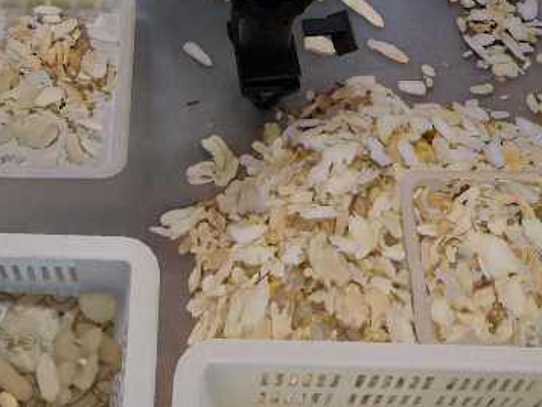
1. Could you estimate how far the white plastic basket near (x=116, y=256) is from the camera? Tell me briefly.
Roughly 70.6 cm.
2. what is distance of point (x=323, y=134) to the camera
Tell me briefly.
Point (x=323, y=134) sits about 92.7 cm away.
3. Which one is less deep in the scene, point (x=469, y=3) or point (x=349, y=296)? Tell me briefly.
The closer one is point (x=349, y=296).
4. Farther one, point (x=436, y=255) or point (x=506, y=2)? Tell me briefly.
That's point (x=506, y=2).
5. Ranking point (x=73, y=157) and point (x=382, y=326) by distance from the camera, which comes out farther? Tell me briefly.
Point (x=73, y=157), I'd say.
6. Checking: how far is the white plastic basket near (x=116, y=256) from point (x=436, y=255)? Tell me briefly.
About 29.9 cm.
